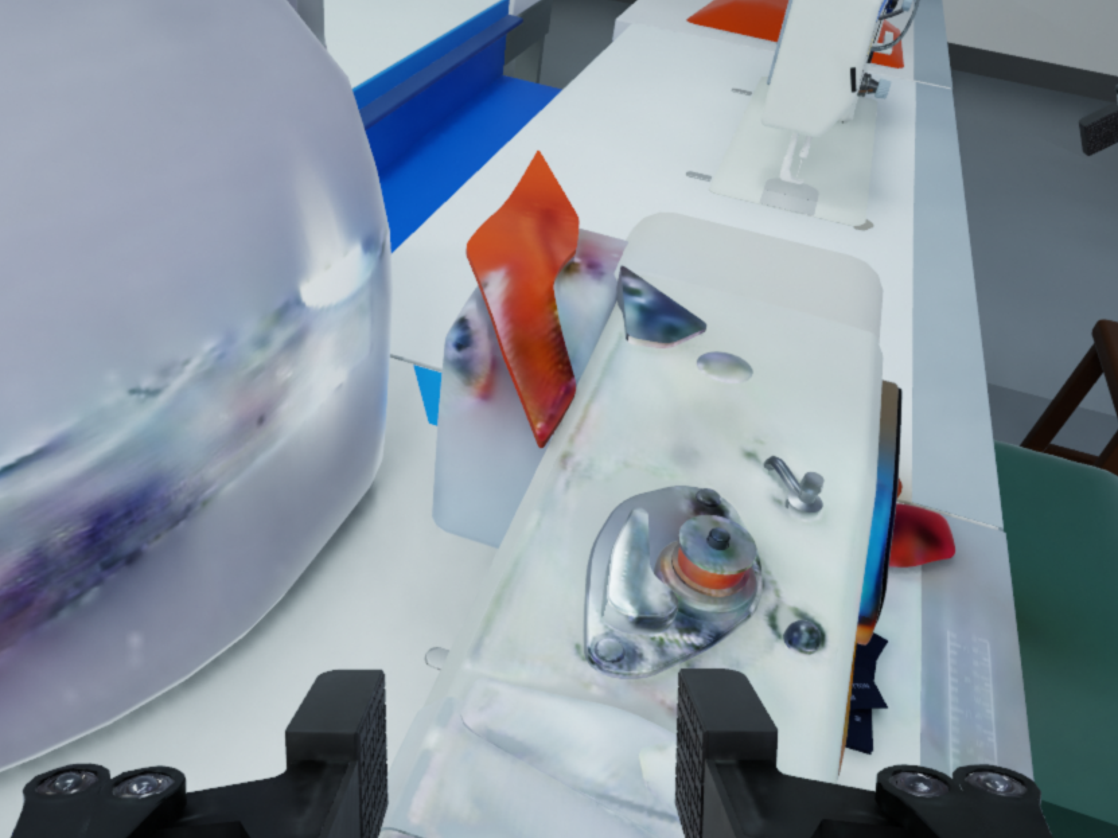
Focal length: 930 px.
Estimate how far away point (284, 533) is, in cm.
47.1
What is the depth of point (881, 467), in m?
0.334
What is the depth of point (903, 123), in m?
1.334
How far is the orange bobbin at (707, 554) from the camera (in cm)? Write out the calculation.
Real span ≈ 1.9 cm
Edges: (678, 544), (749, 568)
Span in the image = √((749 − 678)² + (568 − 544)²) = 75 px
Depth = focal length × real span / span in the image = 930 × 1.9 / 75 = 23.6 cm
